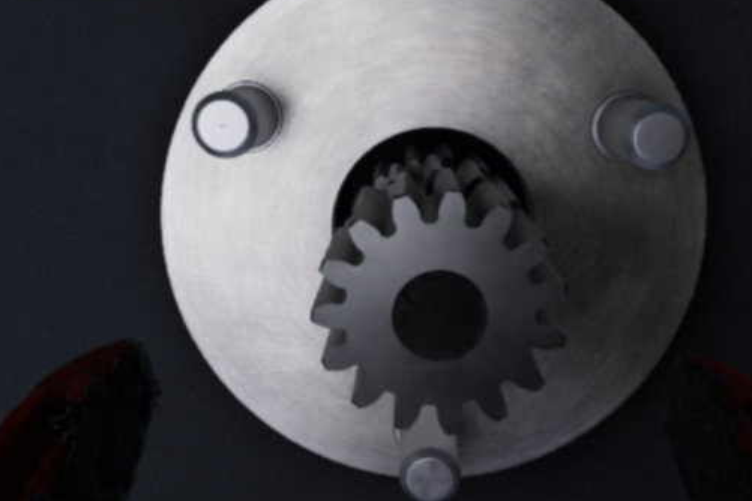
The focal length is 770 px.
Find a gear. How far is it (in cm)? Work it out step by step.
Pixel: (502, 308)
Endpoints: (356, 202), (501, 388)
Apparent size = sqrt((501 - 356)**2 + (388 - 202)**2) = 236 px
Physical size ~ 4.0 cm
Distance = focal length * physical size / apparent size = 770 * 4.0 / 236 = 13.1 cm
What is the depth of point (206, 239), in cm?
19.4
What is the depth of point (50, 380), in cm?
7.8
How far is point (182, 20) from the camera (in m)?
0.192
